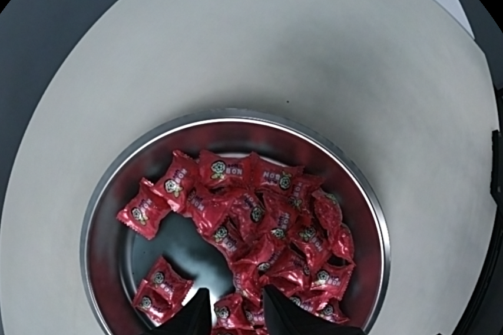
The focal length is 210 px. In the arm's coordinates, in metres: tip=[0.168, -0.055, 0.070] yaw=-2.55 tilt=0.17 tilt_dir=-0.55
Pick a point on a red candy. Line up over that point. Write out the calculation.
Red candy: at (242, 284)
Where the gripper would land: (238, 284)
Gap right in the picture ~ 0.003 m
Gap up in the picture ~ 0.002 m
Picture right, in the arm's axes = (cos(yaw), sin(yaw)) = (cos(-2.55), sin(-2.55)) = (-0.830, -0.558)
Picture up, in the arm's axes = (-sin(yaw), cos(yaw)) = (0.558, -0.830)
Move = gap right * picture right + gap up * picture up = 0.003 * (-0.830, -0.558) + 0.002 * (0.558, -0.830) = (-0.001, -0.003) m
Goal = tip + move = (0.168, -0.055) + (-0.001, -0.003) = (0.167, -0.058) m
Length of the move = sqrt((-0.001)**2 + (-0.003)**2) = 0.003 m
Lined up before the move (within 0.02 m)? 0.003 < 0.02, so yes
